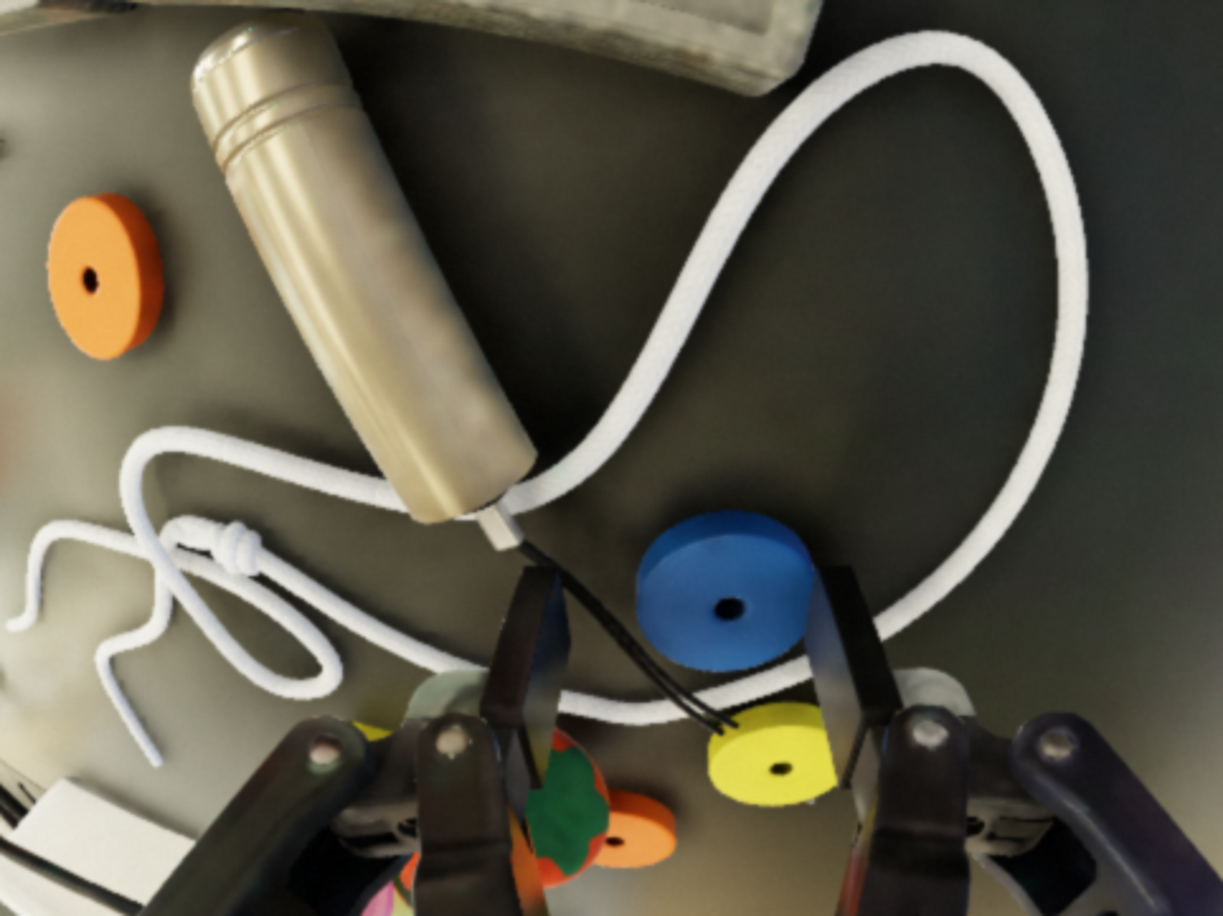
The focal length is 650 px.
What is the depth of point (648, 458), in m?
0.119
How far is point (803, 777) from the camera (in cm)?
14.4
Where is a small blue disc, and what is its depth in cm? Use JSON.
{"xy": [765, 572], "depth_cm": 11.7}
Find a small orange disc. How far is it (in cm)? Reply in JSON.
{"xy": [92, 252], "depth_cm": 9.3}
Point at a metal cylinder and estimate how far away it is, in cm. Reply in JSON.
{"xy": [326, 216], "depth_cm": 7.9}
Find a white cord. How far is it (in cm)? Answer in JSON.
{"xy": [909, 49], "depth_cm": 8.4}
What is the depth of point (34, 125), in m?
0.089
